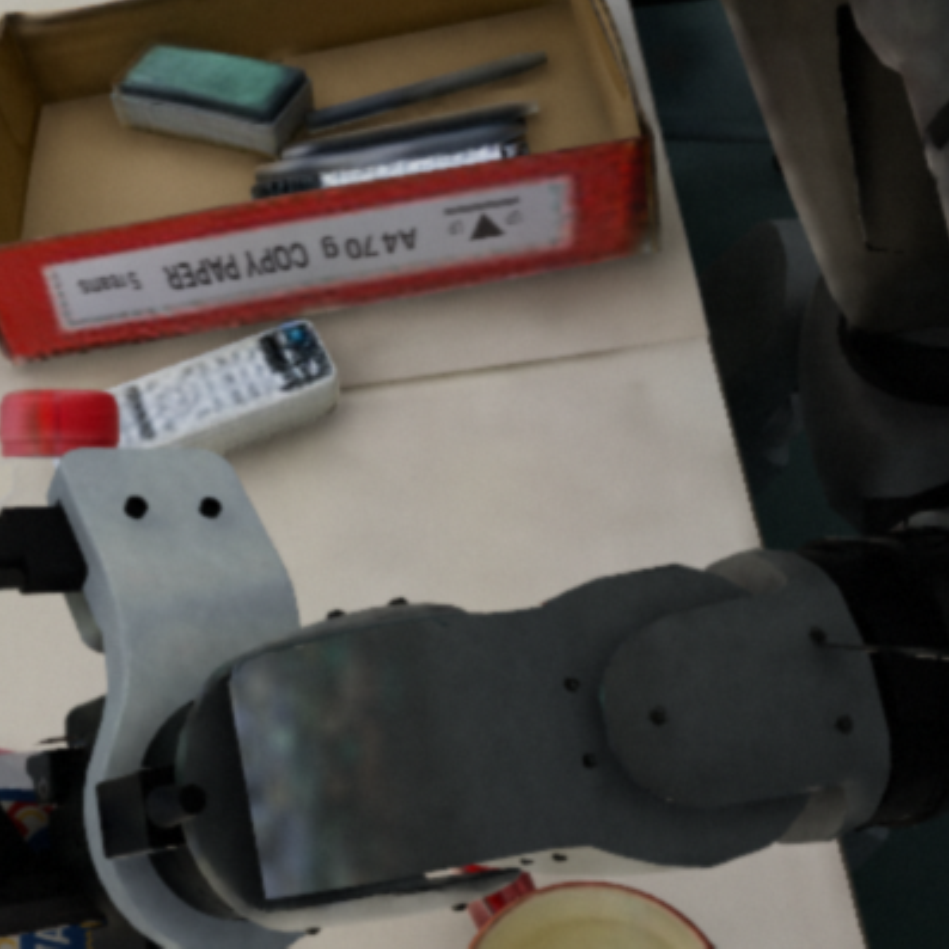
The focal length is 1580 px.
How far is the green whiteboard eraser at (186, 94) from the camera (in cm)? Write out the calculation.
Physical size ~ 11.2 cm
Edges: (112, 82), (303, 115)
Size in pixels = sqrt((303 - 112)**2 + (115 - 82)**2) = 194 px
Depth = focal length * physical size / size in pixels = 1580 * 11.2 / 194 = 91.2 cm
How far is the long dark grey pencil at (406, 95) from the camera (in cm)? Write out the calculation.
Physical size ~ 13.8 cm
Edges: (306, 124), (547, 56)
Size in pixels = sqrt((547 - 306)**2 + (124 - 56)**2) = 250 px
Depth = focal length * physical size / size in pixels = 1580 * 13.8 / 250 = 87.2 cm
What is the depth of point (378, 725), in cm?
27.1
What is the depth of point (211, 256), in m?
0.759
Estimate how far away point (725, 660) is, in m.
0.291
